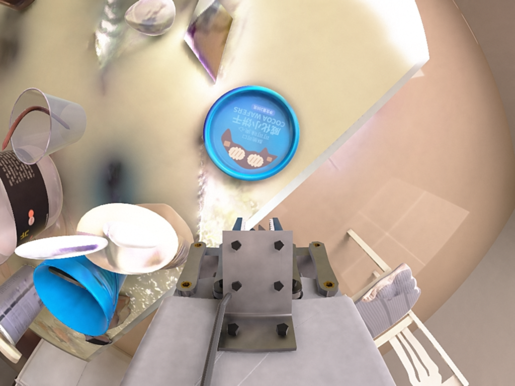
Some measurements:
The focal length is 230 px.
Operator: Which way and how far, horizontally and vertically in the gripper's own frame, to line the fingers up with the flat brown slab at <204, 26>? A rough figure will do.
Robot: 0.06 m left and 0.23 m up.
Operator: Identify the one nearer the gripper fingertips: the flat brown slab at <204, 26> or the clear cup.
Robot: The flat brown slab.
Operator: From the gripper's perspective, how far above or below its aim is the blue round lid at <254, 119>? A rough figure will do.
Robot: 0.10 m up.
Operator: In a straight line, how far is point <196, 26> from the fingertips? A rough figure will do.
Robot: 0.25 m.
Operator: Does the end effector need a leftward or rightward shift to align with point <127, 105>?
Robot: Left.
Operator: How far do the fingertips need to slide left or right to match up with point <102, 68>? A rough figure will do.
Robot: 0.21 m left.
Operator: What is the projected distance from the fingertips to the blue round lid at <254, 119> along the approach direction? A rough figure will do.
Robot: 0.08 m.
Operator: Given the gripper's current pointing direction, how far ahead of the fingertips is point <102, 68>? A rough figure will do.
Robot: 0.07 m.
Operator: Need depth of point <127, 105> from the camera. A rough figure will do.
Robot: 0.25 m.
